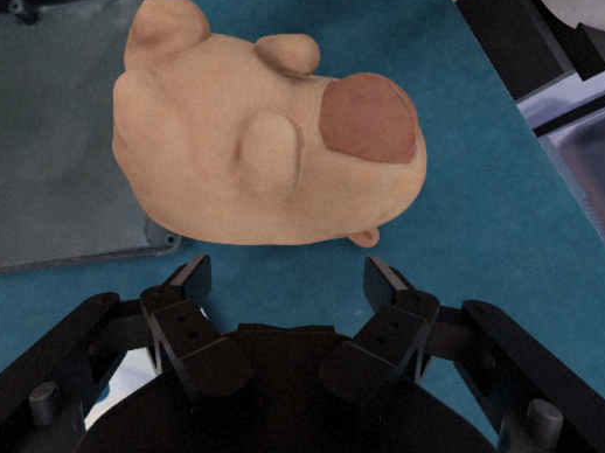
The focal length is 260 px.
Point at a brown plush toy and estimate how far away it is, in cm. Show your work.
Position in the image: (347, 146)
Opposite edges: (113, 92), (419, 191)
Apparent span = √((419 − 113)² + (191 − 92)²) = 322 px
Real span ≈ 17.7 cm
Distance = focal length × real span / apparent span = 260 × 17.7 / 322 = 14.3 cm
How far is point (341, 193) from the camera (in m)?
0.149
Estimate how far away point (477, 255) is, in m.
0.240
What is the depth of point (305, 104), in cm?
14.2
